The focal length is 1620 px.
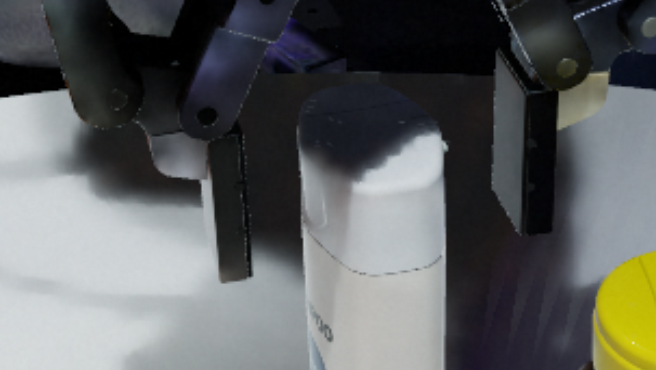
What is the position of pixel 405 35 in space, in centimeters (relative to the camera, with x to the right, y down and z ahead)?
(4.5, -8.6, 93.2)

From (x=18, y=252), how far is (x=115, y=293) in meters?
0.042

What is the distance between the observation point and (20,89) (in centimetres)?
83.2

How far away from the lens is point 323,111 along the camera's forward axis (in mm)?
358

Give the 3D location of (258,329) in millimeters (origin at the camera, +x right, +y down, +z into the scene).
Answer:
(-21, 44, 486)

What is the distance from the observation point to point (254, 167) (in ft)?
1.850

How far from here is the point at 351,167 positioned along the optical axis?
338 millimetres

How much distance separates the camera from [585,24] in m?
0.336

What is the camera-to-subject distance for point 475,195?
1.786 feet

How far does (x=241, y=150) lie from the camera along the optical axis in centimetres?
33.0

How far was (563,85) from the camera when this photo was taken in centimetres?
33.6

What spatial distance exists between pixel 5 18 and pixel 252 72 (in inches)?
19.76

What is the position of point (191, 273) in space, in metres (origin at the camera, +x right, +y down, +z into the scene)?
(-0.043, 0.028, 0.511)

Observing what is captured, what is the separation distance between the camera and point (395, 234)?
338 millimetres

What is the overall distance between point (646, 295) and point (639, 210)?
0.224 m
